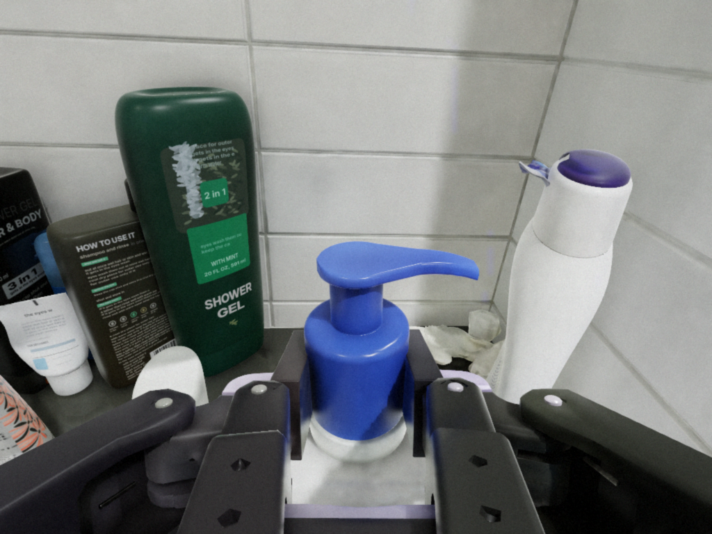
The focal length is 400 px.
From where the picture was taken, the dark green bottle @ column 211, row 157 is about 10.0 inches away.
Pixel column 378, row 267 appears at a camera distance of 3.8 inches.
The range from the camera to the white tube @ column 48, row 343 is 11.8 inches.
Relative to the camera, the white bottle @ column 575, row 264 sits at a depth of 6.0 inches.
